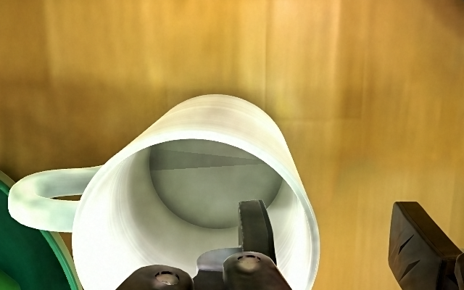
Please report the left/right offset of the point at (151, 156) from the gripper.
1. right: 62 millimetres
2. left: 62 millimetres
2.

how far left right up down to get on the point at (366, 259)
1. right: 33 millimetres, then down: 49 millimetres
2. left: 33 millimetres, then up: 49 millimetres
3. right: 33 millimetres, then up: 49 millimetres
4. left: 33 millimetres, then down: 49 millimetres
1.

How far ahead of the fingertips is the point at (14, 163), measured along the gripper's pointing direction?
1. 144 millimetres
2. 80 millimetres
2.

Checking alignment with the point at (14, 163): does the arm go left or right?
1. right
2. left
2.

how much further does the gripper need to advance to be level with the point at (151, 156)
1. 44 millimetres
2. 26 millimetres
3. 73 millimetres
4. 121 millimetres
3.

